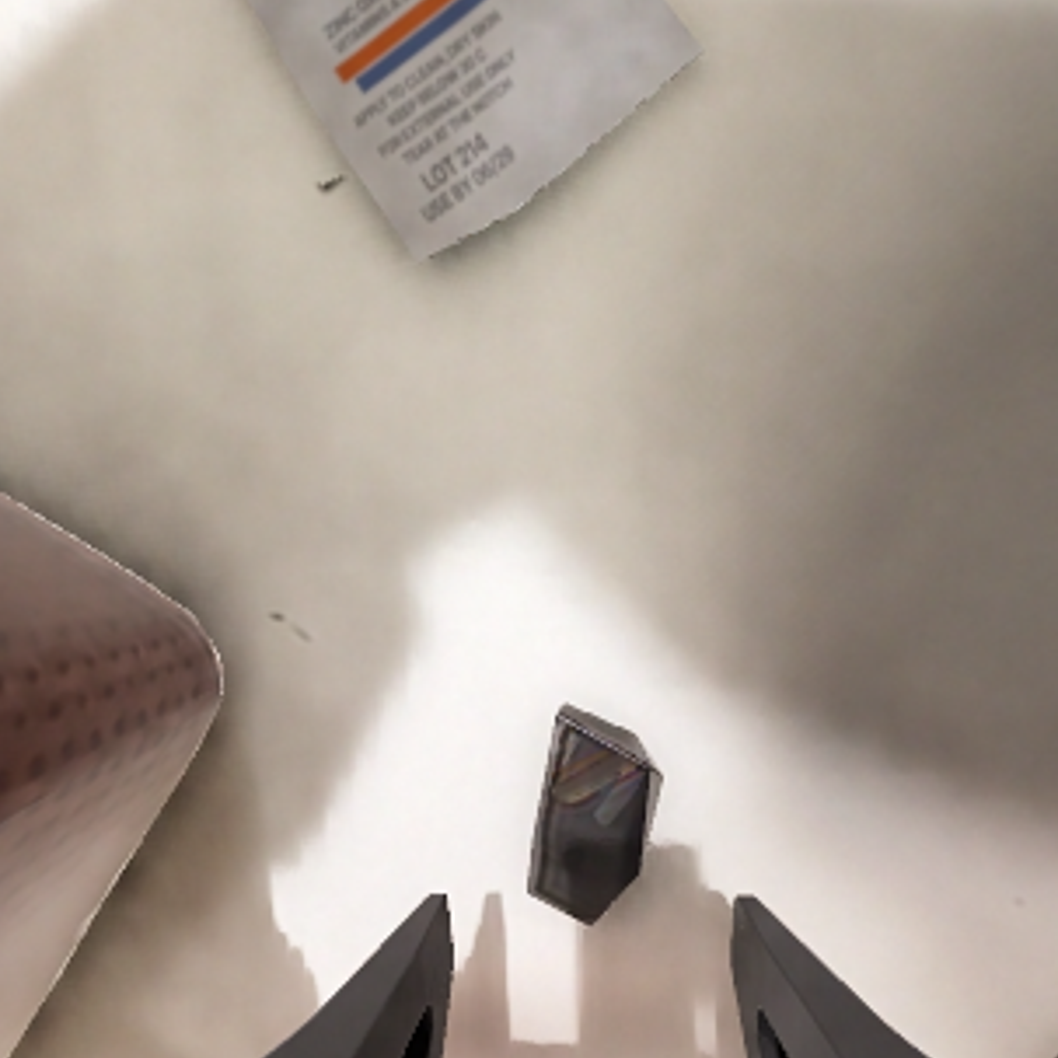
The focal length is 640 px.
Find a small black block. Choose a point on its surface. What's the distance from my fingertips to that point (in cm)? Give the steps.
Where the fingertips would meet: at (590, 925), depth ~ 10.2 cm
Small black block: at (591, 752), depth ~ 12.6 cm
Ahead = object depth - fingertip depth = 12.6 - 10.2 = 2.4 cm
Right of the fingertips ~ 0.2 cm
Down from the fingertips ~ -2.2 cm
Total distance = sqrt(ahead**2 + right**2 + down**2) = sqrt(2.4**2 + 0.2**2 + (-2.2)**2) = 3.3 cm
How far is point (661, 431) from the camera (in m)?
0.126
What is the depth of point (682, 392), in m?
0.124
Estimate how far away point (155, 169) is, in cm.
13.5
